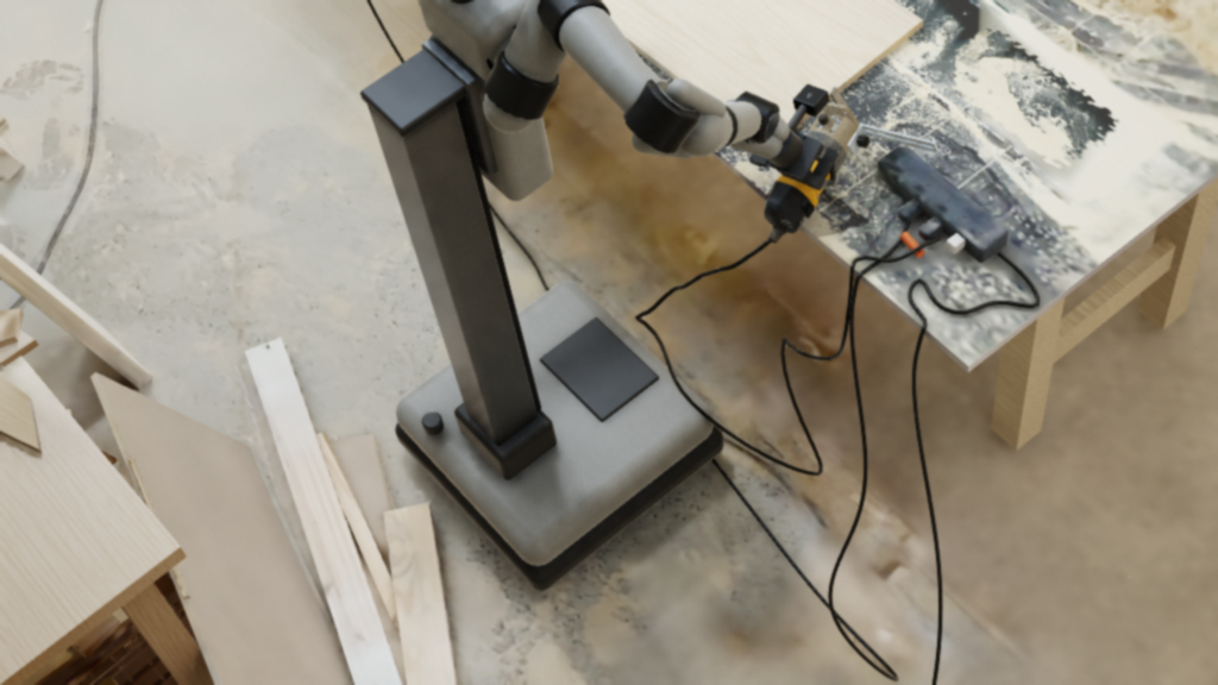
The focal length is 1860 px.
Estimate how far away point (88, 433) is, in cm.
397.8
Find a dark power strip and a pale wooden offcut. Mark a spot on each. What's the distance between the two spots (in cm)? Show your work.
Dark power strip: pixel (962, 212), depth ≈ 290.3 cm
Pale wooden offcut: pixel (419, 559), depth ≈ 367.9 cm
Gap in the image plane ≈ 112.2 cm
Depth gap = 367.9 - 290.3 = 77.6 cm
Distance = √(gap in the image plane² + depth gap²) = √(112.2² + 77.6²) = 136.4 cm
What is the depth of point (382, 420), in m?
3.917
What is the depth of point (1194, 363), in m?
3.790
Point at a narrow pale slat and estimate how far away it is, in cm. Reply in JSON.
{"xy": [343, 597], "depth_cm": 364.4}
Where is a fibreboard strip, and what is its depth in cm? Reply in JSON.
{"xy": [351, 454], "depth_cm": 386.6}
